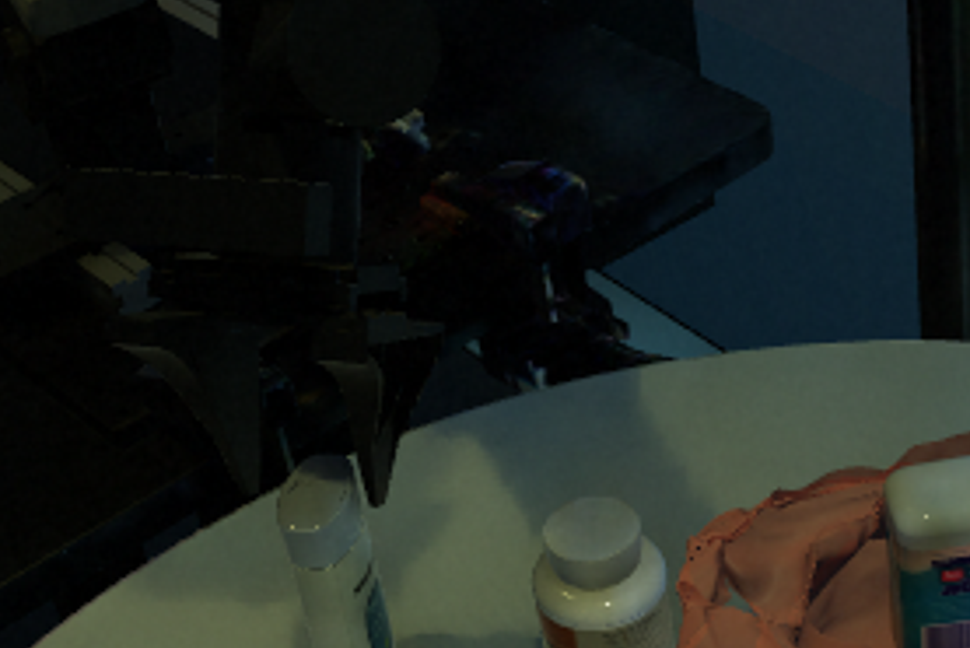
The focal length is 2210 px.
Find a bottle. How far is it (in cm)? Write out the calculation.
Location: (628, 621)
Endpoints: (543, 646), (671, 628)
Size in the image = √((671 - 543)² + (646 - 628)²) = 129 px
Actual size ≈ 5.4 cm
Depth = focal length × actual size / size in the image = 2210 × 5.4 / 129 = 92.5 cm
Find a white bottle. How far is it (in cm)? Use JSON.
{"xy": [330, 611], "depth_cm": 91.4}
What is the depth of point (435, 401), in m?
2.89
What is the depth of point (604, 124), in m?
1.37
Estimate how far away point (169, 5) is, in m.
1.47
